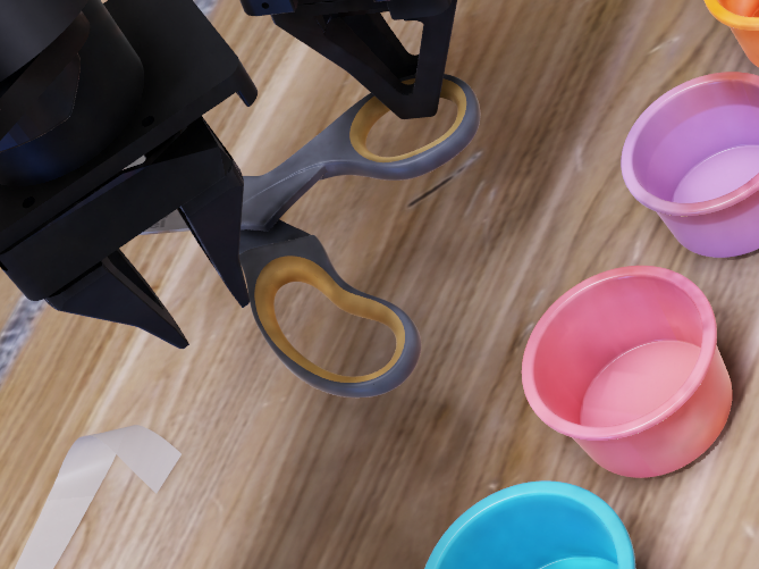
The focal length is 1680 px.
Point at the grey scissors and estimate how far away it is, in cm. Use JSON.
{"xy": [263, 247], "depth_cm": 61.4}
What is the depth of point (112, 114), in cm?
46.7
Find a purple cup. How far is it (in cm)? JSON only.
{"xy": [735, 173], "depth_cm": 63.7}
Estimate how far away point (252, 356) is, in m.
0.711
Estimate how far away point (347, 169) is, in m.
0.626
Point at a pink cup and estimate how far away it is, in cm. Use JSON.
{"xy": [650, 388], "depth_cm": 59.9}
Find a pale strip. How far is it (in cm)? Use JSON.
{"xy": [152, 463], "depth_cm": 69.5}
